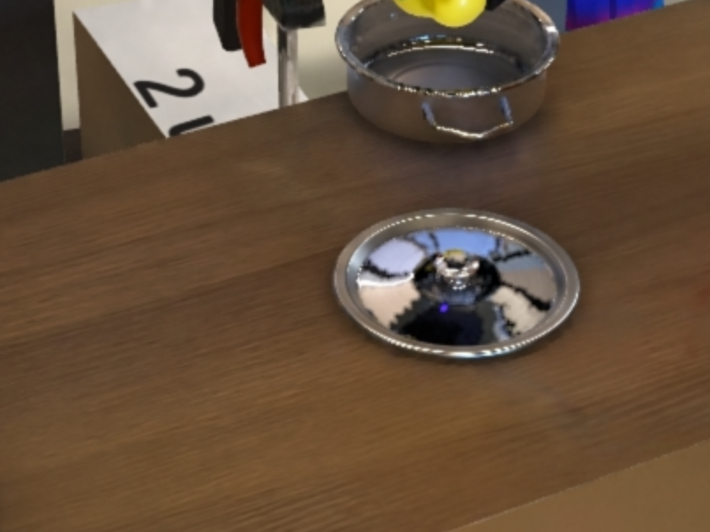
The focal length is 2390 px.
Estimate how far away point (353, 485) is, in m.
0.85
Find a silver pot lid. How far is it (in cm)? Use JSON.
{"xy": [414, 289], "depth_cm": 94.8}
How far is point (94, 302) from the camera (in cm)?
94.7
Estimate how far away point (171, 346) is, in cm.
92.3
